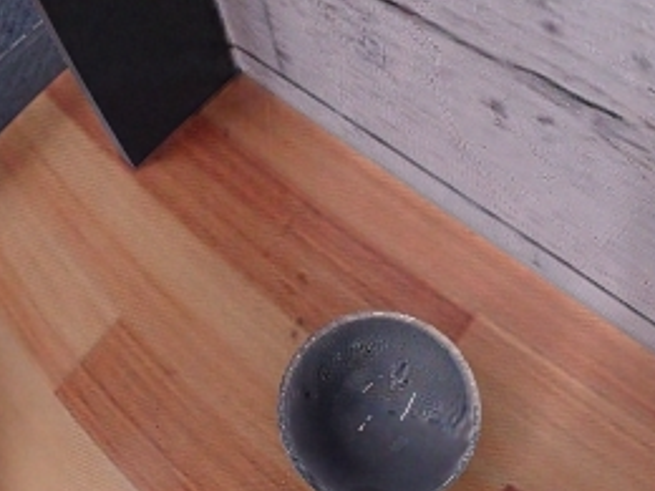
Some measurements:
**Question:** Between the spot at (442, 200) and the spot at (593, 61), how far is it? In cm, please.
**Answer:** About 7.7 cm.

**Question:** For this image, determine the depth of the spot at (442, 200). In cm, please.
**Answer:** About 15.0 cm.

**Question:** Has the spot at (240, 479) got more than 7 cm of space between it and the camera? Answer yes or no.
**Answer:** Yes.

**Question:** Quick one: depth of the spot at (227, 328)? In cm, please.
**Answer:** About 15.0 cm.

**Question:** Estimate the camera's range to the spot at (457, 69). In cm, please.
**Answer:** About 10.1 cm.

**Question:** Of the spot at (253, 21) and the spot at (593, 61), which one is farther from the camera?
**Answer:** The spot at (253, 21).

**Question:** What's the depth to the spot at (46, 288)? In cm, please.
**Answer:** About 16.1 cm.

